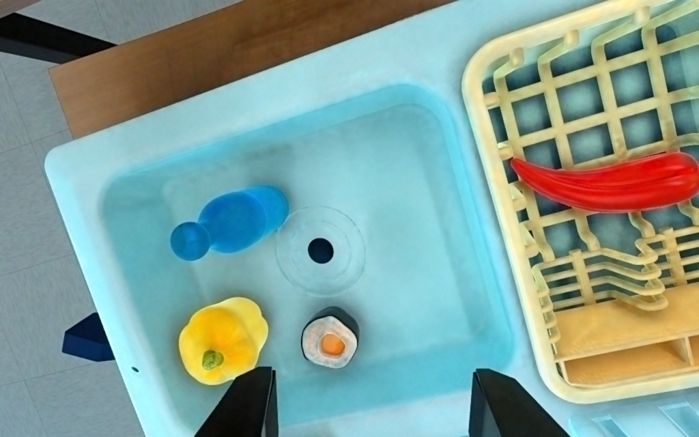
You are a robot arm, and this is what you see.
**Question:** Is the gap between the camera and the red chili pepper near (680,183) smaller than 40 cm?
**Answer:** yes

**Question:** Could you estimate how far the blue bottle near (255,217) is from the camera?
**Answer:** ~23.8 cm

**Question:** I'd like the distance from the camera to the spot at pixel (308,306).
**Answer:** ~31.1 cm

